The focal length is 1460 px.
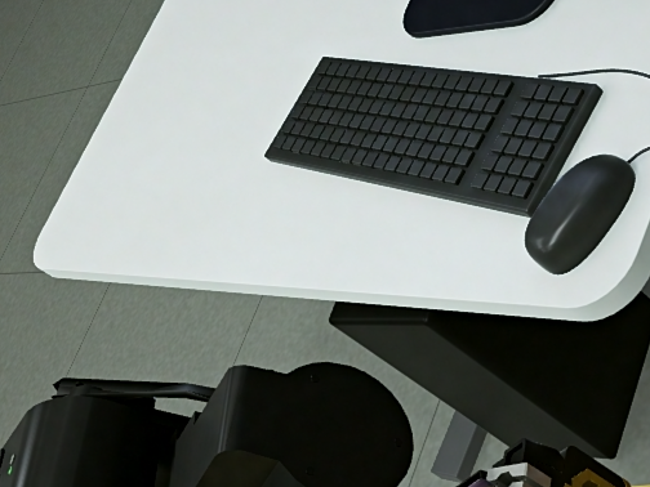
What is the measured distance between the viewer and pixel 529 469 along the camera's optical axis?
53.7 centimetres

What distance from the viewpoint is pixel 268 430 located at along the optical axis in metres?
0.514

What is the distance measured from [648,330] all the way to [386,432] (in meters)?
1.694

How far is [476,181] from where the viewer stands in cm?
131.5

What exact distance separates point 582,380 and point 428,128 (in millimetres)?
763

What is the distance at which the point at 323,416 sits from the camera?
0.526 meters

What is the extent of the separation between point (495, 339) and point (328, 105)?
0.523m

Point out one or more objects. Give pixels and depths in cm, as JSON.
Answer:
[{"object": "mouse", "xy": [597, 209], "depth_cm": 118.1}, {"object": "keyboard", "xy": [338, 115], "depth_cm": 153.6}]

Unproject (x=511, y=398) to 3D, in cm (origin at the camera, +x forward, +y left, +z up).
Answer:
(201.5, -25.8, -21.5)

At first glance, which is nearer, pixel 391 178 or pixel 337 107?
pixel 391 178

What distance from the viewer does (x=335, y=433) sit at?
0.523m

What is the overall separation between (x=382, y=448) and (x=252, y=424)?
0.049 metres

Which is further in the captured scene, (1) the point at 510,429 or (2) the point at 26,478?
(1) the point at 510,429

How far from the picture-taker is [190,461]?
0.549 m

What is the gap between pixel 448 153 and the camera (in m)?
1.366

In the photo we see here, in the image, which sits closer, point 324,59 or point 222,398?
point 222,398

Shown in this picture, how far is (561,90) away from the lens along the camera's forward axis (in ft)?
4.251

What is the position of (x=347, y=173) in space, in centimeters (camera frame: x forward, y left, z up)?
(147.9, -2.3, 7.1)
